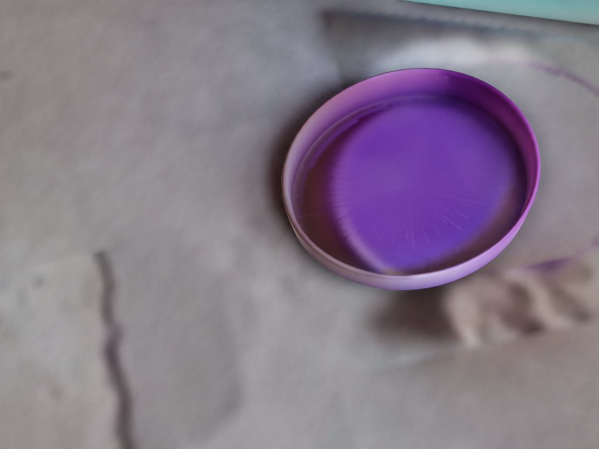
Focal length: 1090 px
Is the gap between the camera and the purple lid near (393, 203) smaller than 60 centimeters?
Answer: yes
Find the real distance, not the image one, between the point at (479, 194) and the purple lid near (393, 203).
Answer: About 3.3 centimeters.
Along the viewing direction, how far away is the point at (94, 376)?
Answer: The point at (94, 376) sits about 39.8 centimeters away.
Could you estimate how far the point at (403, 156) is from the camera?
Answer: Its depth is about 42.6 centimeters.
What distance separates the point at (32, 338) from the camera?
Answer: About 40.6 centimeters.
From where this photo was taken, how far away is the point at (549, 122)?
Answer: It's about 43.1 centimeters away.
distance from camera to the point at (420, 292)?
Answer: I'd say 40.4 centimeters.
